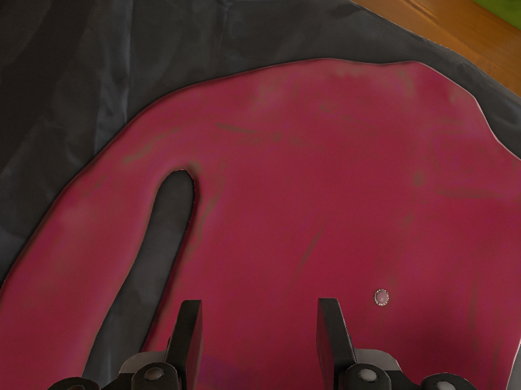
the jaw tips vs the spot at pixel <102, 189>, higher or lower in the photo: Lower.
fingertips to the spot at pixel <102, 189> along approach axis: 31.8 cm.
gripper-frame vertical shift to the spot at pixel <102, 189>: Down by 3.4 cm.
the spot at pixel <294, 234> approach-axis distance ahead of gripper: 35.3 cm.
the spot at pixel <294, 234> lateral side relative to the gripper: Right.
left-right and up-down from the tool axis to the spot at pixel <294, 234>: Right by 4.3 cm and down by 10.3 cm.
